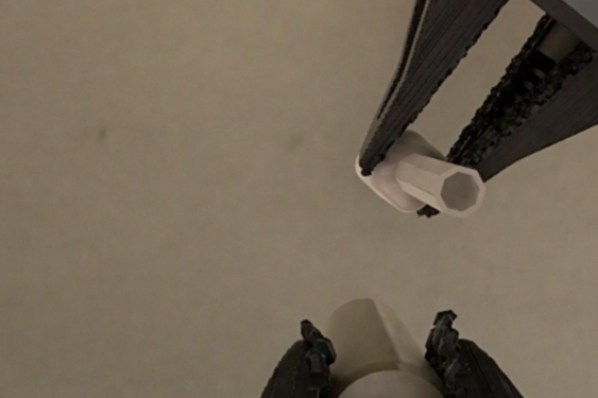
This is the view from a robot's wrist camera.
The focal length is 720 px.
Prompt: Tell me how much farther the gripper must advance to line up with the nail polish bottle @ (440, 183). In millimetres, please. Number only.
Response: 73

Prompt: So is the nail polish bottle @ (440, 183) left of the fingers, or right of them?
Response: right

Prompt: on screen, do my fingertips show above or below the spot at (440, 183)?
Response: below

